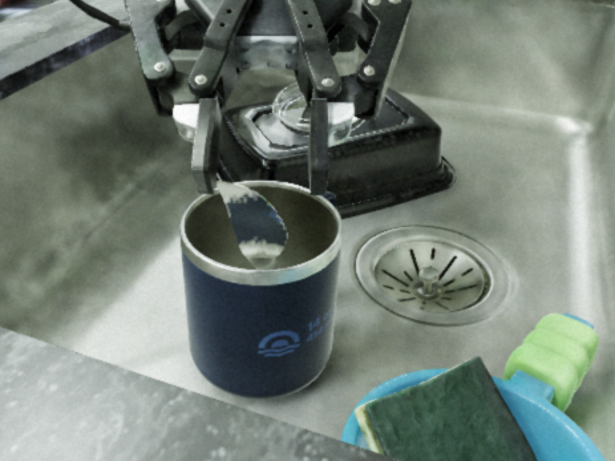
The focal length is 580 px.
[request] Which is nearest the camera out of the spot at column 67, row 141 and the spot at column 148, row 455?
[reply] spot at column 148, row 455
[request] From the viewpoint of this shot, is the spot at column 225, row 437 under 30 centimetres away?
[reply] Yes.
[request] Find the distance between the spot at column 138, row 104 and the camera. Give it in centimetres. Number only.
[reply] 50
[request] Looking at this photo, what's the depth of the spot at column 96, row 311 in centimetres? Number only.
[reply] 39
